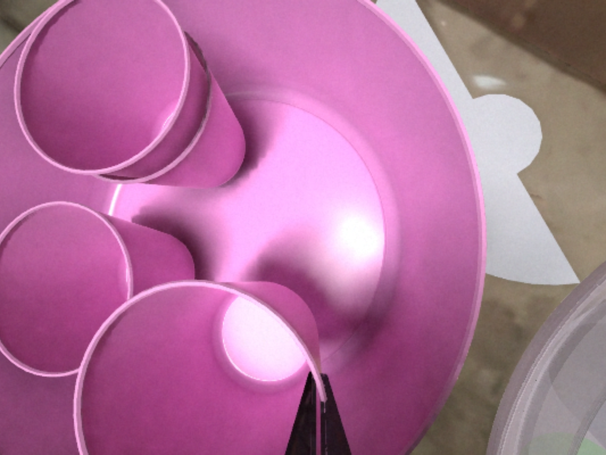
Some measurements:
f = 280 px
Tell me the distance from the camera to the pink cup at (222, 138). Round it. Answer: 15 centimeters
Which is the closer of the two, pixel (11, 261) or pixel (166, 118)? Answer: Pixel (11, 261)
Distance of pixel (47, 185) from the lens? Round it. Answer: 18 centimeters
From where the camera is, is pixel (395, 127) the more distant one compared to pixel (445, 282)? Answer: Yes
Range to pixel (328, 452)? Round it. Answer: 6 centimeters
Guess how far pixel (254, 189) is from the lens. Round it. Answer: 19 centimeters
